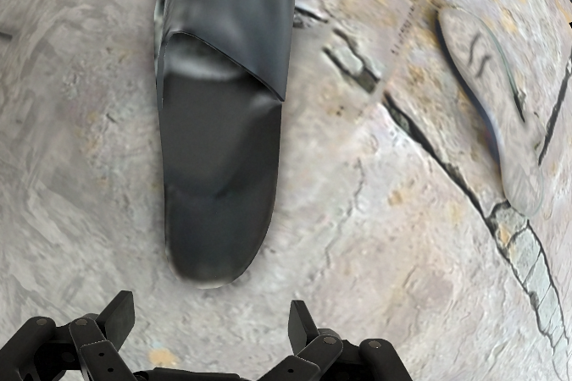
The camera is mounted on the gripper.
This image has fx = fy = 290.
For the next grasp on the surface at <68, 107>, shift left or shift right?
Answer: left
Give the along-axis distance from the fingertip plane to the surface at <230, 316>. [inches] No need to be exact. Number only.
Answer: 3
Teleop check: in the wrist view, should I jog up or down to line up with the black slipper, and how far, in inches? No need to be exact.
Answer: 4 up
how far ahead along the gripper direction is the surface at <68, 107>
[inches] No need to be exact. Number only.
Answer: 3
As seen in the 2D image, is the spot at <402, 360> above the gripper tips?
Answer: no
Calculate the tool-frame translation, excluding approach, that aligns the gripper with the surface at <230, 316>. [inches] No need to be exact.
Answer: 0 right, 2 down
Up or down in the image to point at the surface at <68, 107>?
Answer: up
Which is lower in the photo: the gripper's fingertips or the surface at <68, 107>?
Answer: the gripper's fingertips
